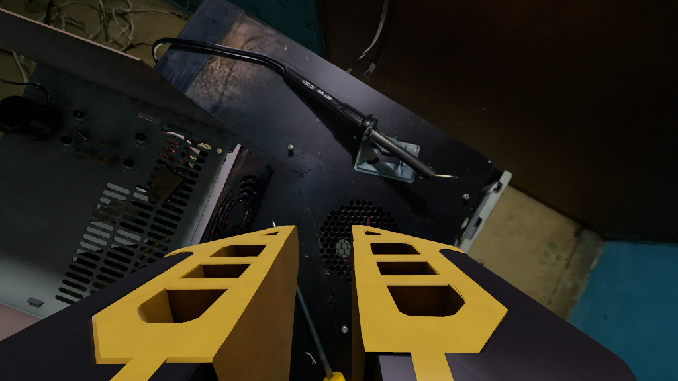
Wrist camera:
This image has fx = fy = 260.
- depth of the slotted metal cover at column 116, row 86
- I'd say 15.0 cm.
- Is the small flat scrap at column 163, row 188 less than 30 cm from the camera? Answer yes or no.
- yes
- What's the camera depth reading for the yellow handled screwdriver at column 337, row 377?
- The depth is 22.5 cm.
